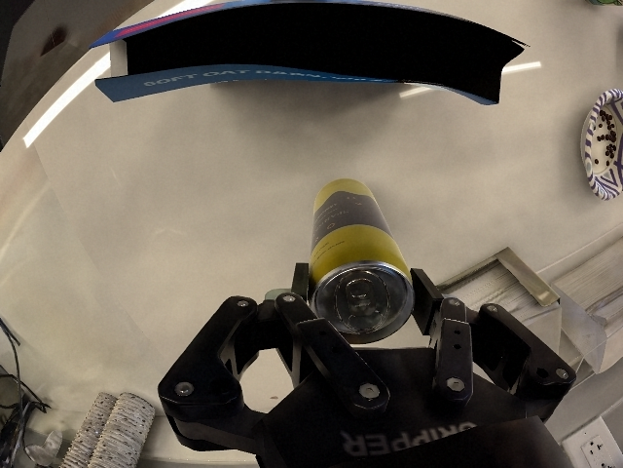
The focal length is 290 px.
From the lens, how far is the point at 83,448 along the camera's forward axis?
0.334m

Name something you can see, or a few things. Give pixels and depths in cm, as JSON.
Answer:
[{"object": "blue snack box", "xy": [333, 53], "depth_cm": 23.0}, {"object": "patterned paper bowl", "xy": [605, 185], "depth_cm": 25.3}, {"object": "metal napkin holder", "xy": [529, 274], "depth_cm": 26.2}, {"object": "drink can", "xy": [357, 297], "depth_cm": 13.9}]

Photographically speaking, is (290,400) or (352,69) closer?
(290,400)

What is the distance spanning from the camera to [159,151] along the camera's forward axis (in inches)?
10.56

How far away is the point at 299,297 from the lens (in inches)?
4.65

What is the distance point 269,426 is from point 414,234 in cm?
28.0

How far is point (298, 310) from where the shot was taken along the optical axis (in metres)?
0.109

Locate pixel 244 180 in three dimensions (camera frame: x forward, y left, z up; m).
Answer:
(0.283, 0.067, 0.053)

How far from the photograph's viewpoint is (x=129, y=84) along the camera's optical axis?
0.333 feet

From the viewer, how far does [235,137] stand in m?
0.265

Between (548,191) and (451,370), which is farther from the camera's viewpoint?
(548,191)

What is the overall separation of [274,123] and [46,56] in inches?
64.68

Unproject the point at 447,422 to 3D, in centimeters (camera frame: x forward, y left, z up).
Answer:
(6.1, -3.6, -5.0)

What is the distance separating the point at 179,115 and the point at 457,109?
0.908ft

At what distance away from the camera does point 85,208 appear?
29.3 centimetres

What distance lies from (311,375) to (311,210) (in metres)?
0.225

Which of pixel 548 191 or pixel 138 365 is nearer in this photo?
pixel 548 191

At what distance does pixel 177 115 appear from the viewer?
0.253 meters
